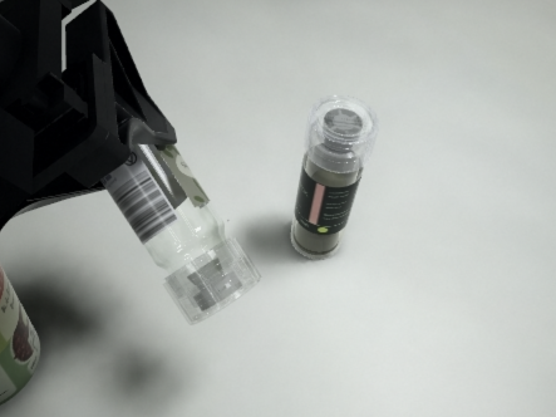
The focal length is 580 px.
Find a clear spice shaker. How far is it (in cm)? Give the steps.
Position in the image: (217, 273)
Endpoints: (145, 248), (211, 204)
Span in pixels = √((211 - 145)² + (248 - 204)²) = 79 px
Actual span ≈ 4.2 cm
Distance = focal length × actual span / span in pixels = 580 × 4.2 / 79 = 30.8 cm
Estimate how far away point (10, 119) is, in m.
0.149
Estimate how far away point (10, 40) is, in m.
0.204
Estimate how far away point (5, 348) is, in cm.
33.4
